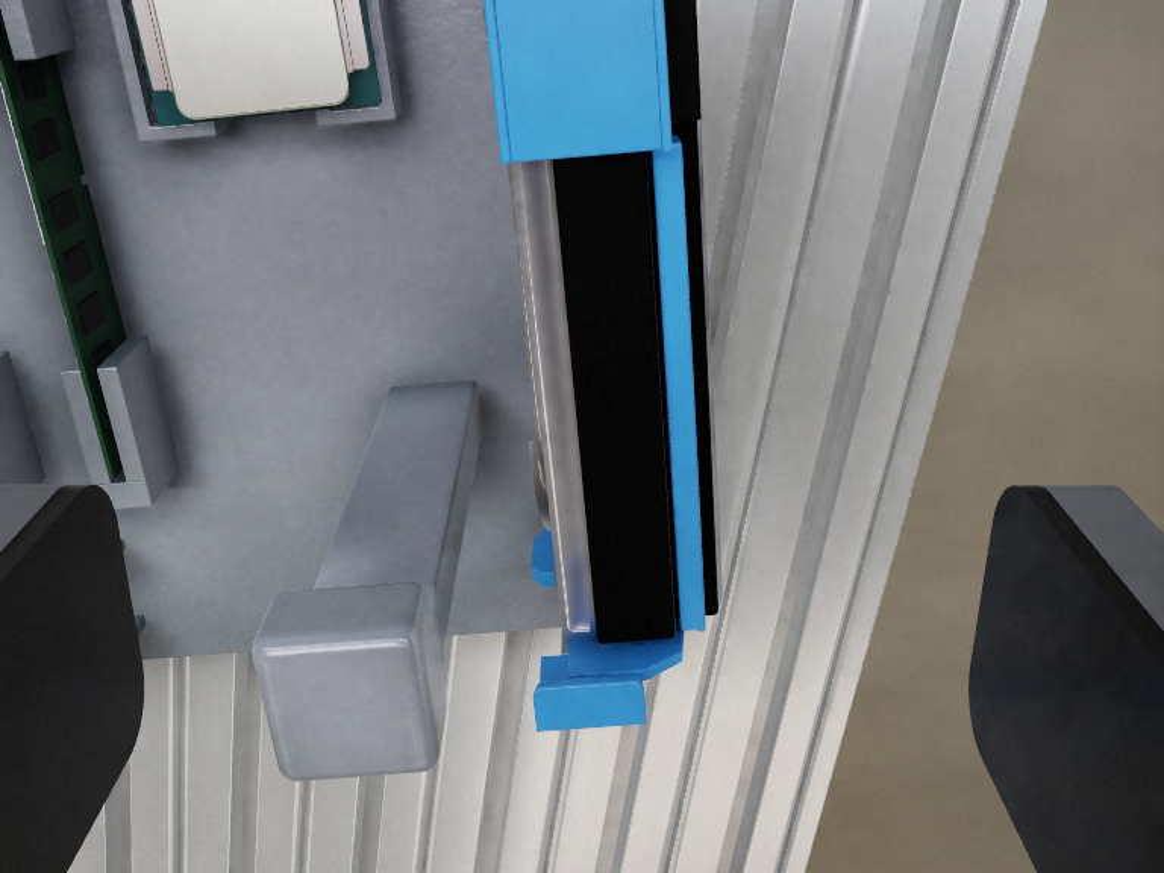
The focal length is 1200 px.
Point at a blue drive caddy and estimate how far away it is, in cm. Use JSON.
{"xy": [628, 87], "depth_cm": 14.3}
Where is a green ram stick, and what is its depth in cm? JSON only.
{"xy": [93, 294], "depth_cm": 29.7}
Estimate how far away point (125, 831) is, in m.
0.41
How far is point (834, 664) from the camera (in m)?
0.37
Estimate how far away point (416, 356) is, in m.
0.32
